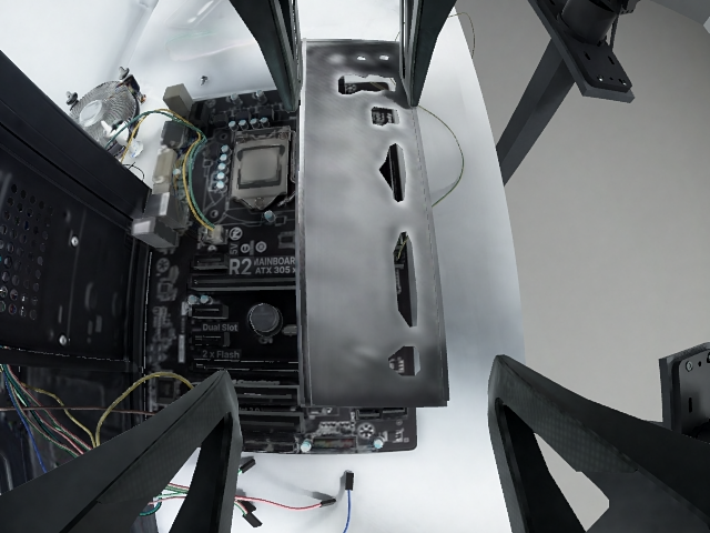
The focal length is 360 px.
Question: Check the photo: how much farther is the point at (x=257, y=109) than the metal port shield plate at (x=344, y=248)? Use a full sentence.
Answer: The point at (x=257, y=109) is farther from the camera than the metal port shield plate at (x=344, y=248) by 17.4 centimeters.

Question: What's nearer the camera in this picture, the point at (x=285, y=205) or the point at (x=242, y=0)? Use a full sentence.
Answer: Comparing the point at (x=285, y=205) and the point at (x=242, y=0), the smaller distance from the camera belongs to the point at (x=242, y=0).

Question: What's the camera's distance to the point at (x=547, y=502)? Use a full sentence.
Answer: The estimated depth of the point at (x=547, y=502) from the camera is 6.9 centimeters.

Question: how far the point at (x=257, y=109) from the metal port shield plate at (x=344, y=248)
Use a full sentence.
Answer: The distance of the point at (x=257, y=109) from the metal port shield plate at (x=344, y=248) is about 23.7 centimeters.

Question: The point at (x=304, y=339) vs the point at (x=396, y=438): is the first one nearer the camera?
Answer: Yes.

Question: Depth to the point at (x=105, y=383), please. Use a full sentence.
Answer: The range from the camera to the point at (x=105, y=383) is 24.6 centimeters.

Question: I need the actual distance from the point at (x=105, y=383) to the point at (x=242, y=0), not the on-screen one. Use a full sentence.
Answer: Measured in 3D, the distance from the point at (x=105, y=383) to the point at (x=242, y=0) is 29.6 centimeters.

